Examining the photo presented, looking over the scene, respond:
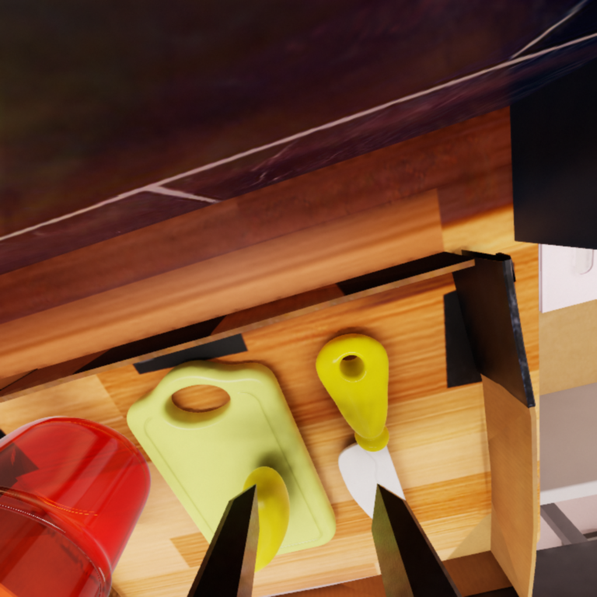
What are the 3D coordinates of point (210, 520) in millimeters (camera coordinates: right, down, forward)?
(-50, 126, 141)

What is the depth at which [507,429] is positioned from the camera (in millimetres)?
117

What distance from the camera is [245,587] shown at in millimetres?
72

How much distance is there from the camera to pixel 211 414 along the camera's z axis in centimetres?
12.6

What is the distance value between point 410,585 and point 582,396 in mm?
300

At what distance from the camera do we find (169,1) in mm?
16

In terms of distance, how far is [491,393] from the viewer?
12.1 centimetres

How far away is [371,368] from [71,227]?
0.110m

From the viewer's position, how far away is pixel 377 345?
0.107 meters

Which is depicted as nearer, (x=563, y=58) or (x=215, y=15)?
(x=215, y=15)

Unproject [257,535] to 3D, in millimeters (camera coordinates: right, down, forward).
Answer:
(-15, 89, 93)

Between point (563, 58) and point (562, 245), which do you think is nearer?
point (563, 58)

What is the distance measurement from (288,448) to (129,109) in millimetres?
138

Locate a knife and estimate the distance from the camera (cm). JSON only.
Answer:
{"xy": [363, 383], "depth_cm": 10.7}

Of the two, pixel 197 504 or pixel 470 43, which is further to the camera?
pixel 197 504

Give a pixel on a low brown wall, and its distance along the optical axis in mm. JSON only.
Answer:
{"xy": [228, 323], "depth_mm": 101}

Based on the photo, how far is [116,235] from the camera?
10.0 cm

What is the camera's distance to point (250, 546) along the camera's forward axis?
8.0 cm

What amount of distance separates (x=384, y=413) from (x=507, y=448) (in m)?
0.067
